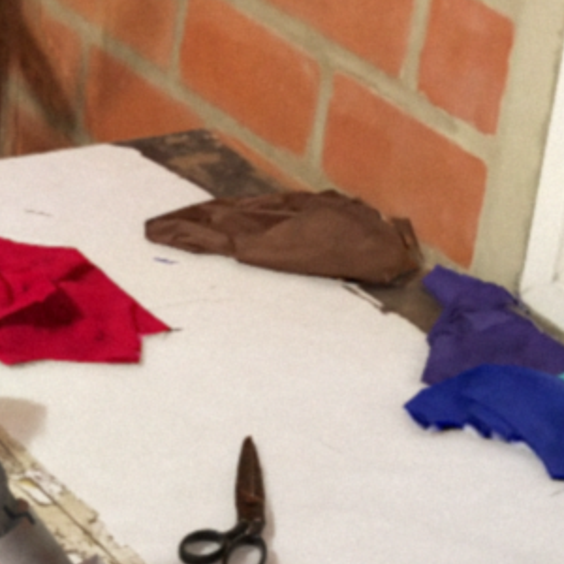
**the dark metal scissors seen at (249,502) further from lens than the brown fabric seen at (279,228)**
no

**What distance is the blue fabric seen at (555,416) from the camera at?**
2.43 m

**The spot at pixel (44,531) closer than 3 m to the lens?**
yes

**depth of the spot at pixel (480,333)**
2.60 m

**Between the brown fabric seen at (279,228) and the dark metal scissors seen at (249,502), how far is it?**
0.62 m

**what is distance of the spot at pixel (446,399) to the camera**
2.45 m

